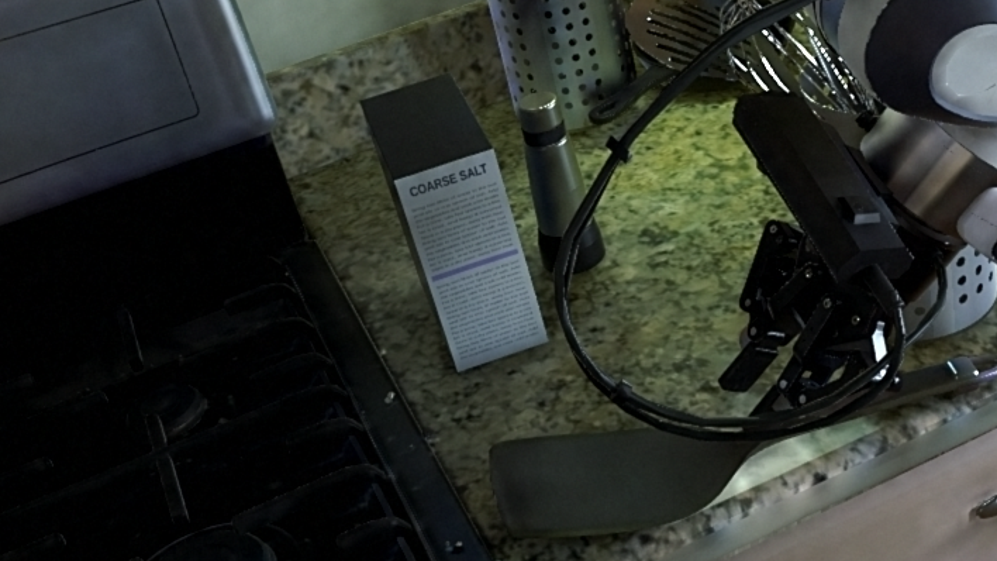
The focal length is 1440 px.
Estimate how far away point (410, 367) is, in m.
1.051
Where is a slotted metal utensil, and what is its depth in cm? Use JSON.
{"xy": [634, 17], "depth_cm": 91.0}
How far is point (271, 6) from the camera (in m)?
1.285
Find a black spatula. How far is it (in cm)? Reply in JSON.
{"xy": [673, 467], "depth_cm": 90.8}
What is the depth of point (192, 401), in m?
1.071
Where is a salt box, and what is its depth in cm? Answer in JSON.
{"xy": [447, 165], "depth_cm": 95.8}
